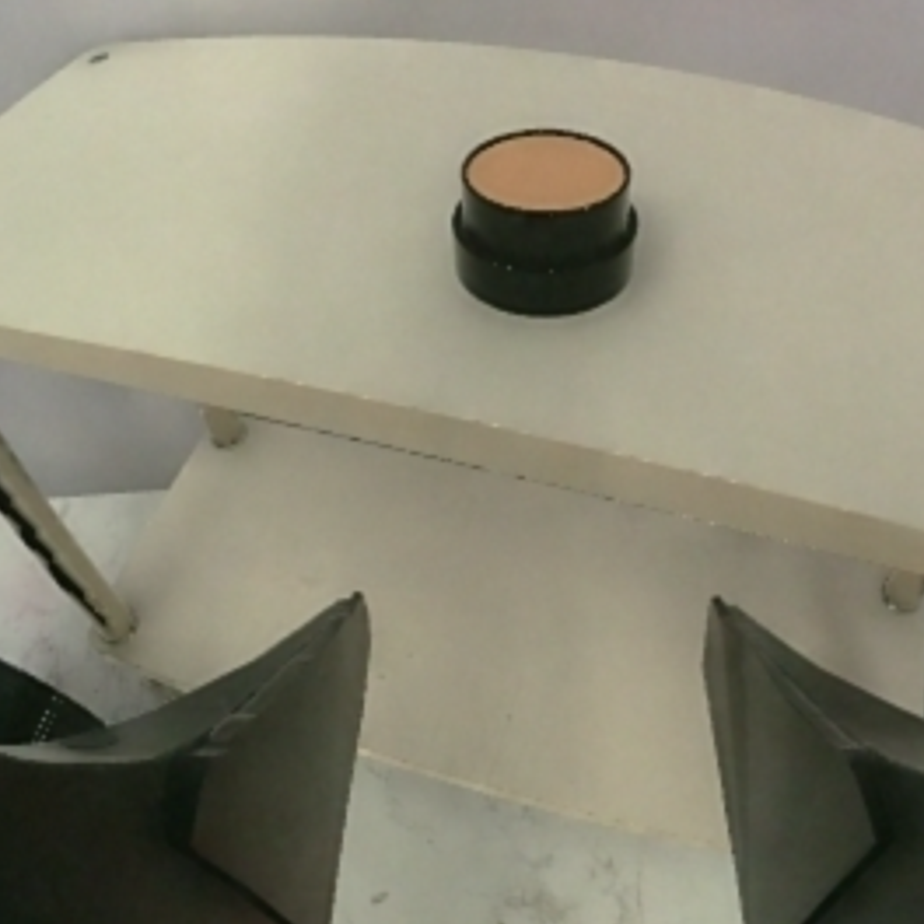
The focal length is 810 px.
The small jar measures 4.6cm across.
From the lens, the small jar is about 17.3cm away.
